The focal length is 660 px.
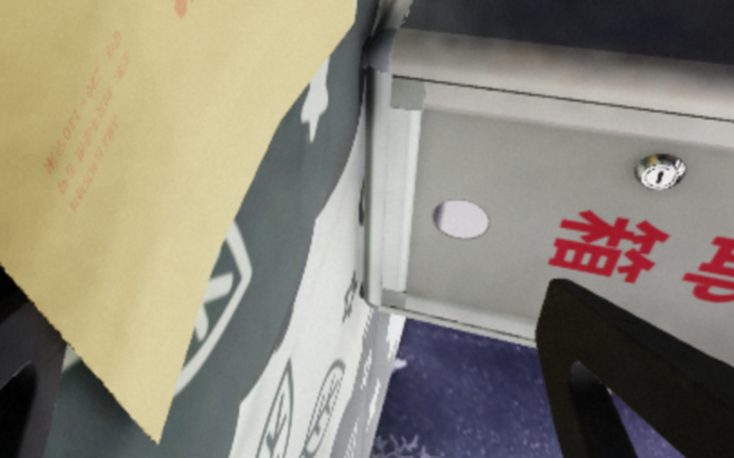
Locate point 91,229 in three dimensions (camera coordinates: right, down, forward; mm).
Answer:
(-48, 0, 111)

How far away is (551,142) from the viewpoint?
0.321 meters

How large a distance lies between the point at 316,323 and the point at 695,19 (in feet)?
0.740

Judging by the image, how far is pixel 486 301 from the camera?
42.0 cm

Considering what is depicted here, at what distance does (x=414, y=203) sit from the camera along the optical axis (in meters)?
0.374

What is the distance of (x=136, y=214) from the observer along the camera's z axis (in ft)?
0.421

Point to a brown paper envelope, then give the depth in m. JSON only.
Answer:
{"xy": [107, 125], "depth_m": 0.113}

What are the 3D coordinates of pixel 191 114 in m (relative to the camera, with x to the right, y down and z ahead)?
(-0.041, -0.027, 0.151)

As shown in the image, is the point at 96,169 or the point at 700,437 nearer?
the point at 700,437

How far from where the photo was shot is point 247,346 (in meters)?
0.237

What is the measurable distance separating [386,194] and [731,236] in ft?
0.545

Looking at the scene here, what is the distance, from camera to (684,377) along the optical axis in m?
0.082

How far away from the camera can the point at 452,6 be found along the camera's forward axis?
1.064ft

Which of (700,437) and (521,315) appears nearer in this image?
(700,437)

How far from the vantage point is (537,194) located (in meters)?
0.347

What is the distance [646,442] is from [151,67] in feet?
2.622

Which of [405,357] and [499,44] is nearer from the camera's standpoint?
[499,44]

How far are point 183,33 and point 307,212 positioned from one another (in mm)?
147
